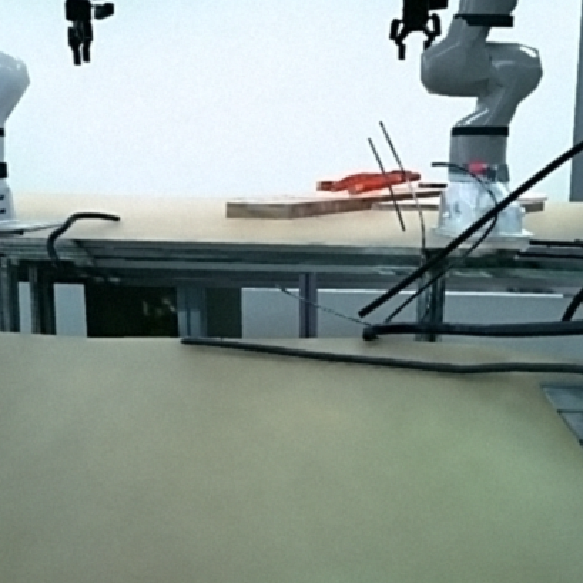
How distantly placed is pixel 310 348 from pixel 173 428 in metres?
0.17

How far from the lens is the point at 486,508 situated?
26.8 centimetres

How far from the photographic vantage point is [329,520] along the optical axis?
0.26m

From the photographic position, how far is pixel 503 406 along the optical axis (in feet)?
1.22

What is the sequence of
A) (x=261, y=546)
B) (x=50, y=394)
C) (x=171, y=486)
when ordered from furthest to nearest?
(x=50, y=394), (x=171, y=486), (x=261, y=546)

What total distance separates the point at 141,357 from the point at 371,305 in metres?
0.18

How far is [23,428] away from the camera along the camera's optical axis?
35.0cm

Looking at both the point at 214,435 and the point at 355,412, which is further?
the point at 355,412

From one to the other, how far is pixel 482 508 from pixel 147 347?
307mm

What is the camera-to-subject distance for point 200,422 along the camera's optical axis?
1.165ft

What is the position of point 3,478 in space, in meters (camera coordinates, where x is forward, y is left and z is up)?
(0.298, 0.139, -0.090)

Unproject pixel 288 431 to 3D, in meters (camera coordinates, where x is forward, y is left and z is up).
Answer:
(0.343, 0.001, -0.079)

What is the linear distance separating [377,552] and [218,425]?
0.447 feet

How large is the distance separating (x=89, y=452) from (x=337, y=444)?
13.1cm

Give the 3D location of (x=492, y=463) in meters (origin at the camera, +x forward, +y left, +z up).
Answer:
(0.305, -0.103, -0.088)

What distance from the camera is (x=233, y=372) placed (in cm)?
43.4

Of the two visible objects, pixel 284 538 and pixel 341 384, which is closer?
pixel 284 538

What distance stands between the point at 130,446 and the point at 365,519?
136 mm

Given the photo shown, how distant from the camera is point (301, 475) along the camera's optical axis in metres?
0.30

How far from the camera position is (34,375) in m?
0.43

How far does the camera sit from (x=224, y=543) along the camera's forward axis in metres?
0.25

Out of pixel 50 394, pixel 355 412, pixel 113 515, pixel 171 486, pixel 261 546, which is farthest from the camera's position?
pixel 50 394
